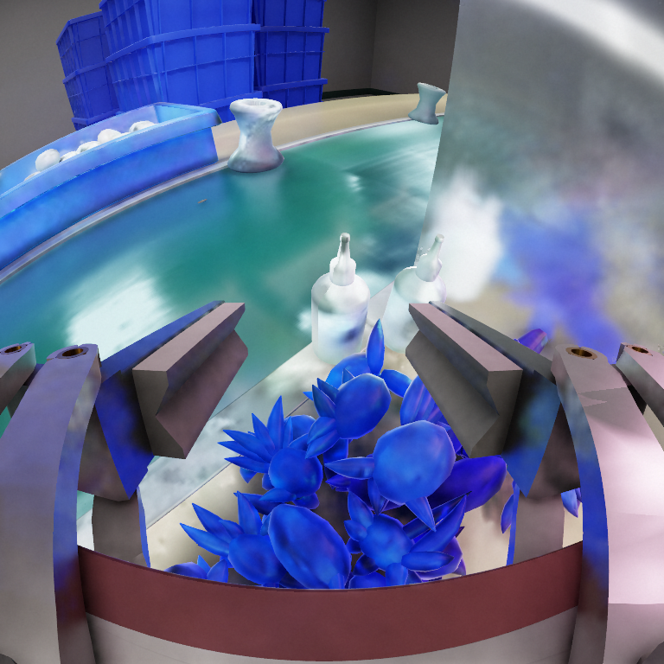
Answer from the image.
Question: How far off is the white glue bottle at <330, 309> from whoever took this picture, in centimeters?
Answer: 19.5 centimeters.

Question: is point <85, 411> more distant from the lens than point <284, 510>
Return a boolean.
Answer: False

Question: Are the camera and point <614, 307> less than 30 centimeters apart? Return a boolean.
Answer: True

